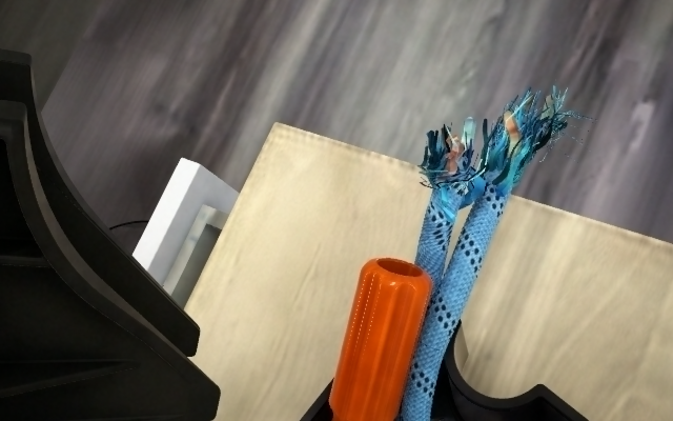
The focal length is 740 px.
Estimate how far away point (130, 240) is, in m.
1.541
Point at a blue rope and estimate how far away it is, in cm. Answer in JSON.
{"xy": [509, 152], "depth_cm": 31.1}
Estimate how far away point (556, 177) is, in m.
1.260
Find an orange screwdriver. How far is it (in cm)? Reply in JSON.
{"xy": [378, 323], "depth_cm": 28.3}
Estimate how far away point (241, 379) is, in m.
0.400
